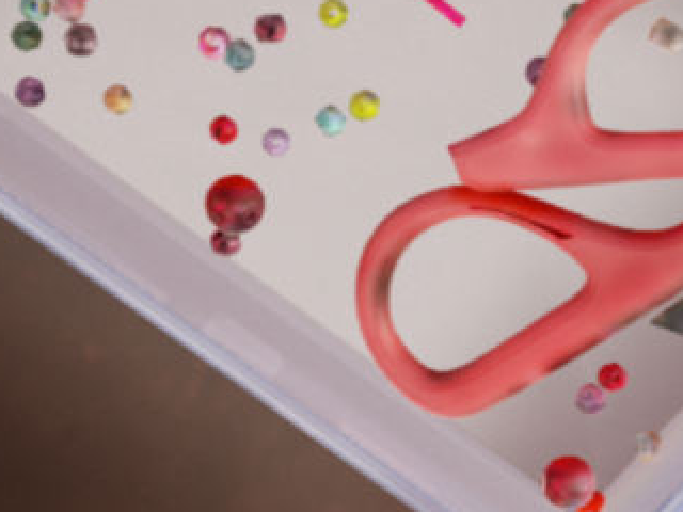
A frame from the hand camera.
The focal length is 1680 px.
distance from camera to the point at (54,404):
8.0 inches.
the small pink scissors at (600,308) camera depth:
7.0 inches.
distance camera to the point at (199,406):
7.9 inches.
